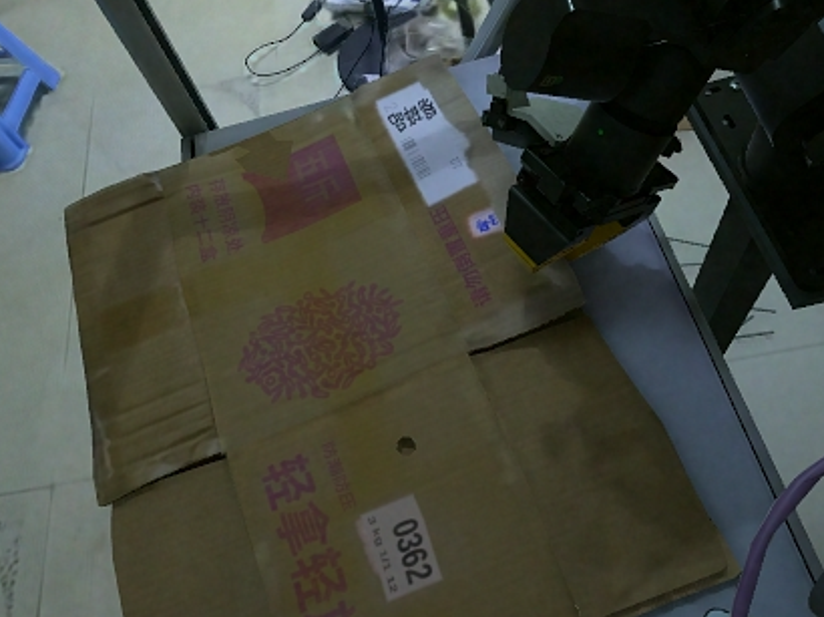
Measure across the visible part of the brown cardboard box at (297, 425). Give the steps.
Actual size ~ 40.0 cm
Endpoints: (96, 499), (590, 318)
Apparent size = sqrt((590 - 96)**2 + (499 - 318)**2) = 526 px
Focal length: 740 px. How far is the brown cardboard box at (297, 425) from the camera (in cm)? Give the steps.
Depth = focal length * actual size / apparent size = 740 * 40.0 / 526 = 56.3 cm
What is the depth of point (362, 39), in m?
1.85
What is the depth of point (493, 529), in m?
0.50
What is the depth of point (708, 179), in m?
1.49
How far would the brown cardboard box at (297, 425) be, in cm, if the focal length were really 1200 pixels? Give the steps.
Depth = focal length * actual size / apparent size = 1200 * 40.0 / 526 = 91.3 cm
